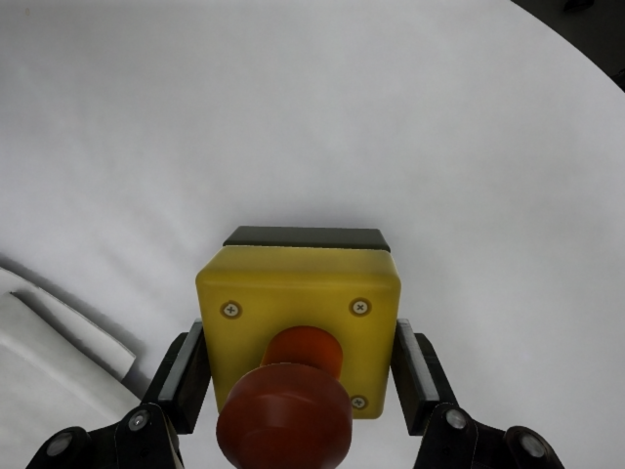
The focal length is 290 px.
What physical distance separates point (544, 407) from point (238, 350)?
25.2 cm

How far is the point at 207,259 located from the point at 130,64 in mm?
114

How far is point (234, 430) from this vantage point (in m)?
0.073

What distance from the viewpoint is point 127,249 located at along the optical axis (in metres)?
0.185

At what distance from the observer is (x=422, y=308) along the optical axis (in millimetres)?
195

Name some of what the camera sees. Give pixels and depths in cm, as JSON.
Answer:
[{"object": "stop button", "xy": [320, 324], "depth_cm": 10.5}]

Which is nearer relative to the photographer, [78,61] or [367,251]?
[367,251]

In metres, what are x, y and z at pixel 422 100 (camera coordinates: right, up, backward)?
(0.058, 0.071, -0.153)

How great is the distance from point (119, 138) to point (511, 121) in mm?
216

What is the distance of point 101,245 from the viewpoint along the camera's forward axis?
18.5 cm

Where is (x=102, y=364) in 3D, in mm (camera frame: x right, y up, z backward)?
(-147, -91, -202)

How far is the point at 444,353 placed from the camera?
20.7 centimetres

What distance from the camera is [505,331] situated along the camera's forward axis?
20.0 cm

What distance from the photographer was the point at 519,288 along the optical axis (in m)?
0.189

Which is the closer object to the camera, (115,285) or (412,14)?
(412,14)

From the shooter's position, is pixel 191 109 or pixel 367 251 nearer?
pixel 367 251

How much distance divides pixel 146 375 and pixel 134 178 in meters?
0.150

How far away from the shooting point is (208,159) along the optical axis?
166 millimetres
